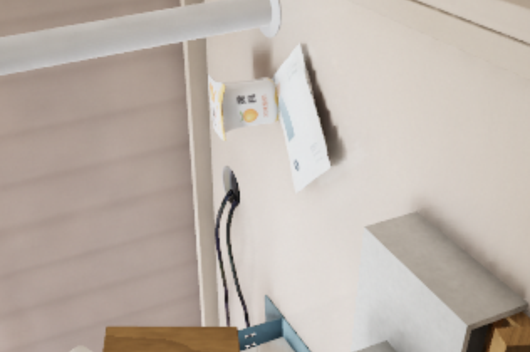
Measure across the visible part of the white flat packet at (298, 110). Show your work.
True size ≈ 11.9 cm
Edges: (287, 58), (313, 180)
Size in the image = √((313 - 287)² + (180 - 58)²) = 125 px
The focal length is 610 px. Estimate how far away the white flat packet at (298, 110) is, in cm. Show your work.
Depth = focal length × true size / size in the image = 610 × 11.9 / 125 = 58.1 cm
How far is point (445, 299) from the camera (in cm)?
37.3
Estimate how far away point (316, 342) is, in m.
0.684
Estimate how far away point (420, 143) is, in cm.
43.1
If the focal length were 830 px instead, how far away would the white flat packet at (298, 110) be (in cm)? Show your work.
Depth = focal length × true size / size in the image = 830 × 11.9 / 125 = 79.0 cm
